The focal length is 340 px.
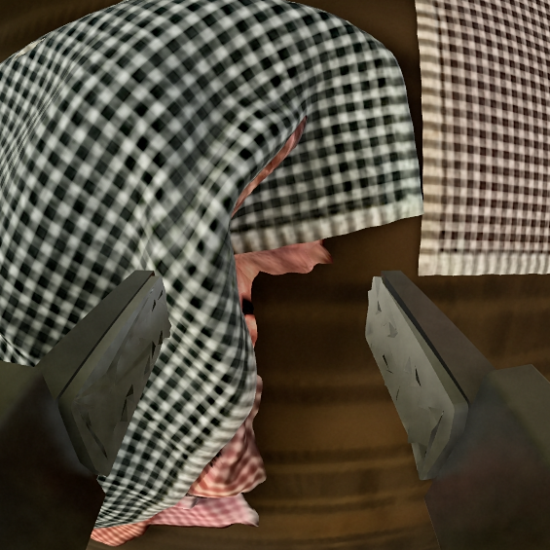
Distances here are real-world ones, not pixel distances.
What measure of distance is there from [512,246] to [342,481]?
20.5cm

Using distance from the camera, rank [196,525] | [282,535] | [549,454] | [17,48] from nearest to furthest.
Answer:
1. [549,454]
2. [17,48]
3. [196,525]
4. [282,535]

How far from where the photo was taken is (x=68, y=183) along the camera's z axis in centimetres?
11.4

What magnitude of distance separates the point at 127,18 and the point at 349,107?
0.370ft

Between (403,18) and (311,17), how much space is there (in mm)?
69

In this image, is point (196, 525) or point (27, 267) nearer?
point (27, 267)

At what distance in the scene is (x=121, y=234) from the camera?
13.2cm

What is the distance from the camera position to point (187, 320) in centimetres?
13.4

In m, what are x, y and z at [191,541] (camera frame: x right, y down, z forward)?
(-0.080, 0.257, 0.251)

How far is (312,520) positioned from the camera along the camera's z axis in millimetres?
238

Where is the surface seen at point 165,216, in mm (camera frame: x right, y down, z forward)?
(-42, -22, 125)

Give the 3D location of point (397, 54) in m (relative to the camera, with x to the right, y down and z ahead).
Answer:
(0.067, -0.119, 0.149)

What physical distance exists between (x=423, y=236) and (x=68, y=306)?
0.182 m

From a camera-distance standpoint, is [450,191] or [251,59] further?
[450,191]

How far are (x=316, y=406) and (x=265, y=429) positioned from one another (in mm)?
38

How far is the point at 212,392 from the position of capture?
0.502ft

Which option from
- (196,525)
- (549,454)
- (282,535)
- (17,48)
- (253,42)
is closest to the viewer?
(549,454)

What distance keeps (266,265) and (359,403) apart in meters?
0.111

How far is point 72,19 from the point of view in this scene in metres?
0.140

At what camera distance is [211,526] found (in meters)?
0.213

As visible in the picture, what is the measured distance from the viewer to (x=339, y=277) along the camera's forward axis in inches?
7.16

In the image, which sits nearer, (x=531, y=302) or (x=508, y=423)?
(x=508, y=423)

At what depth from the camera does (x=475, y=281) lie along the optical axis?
0.183m
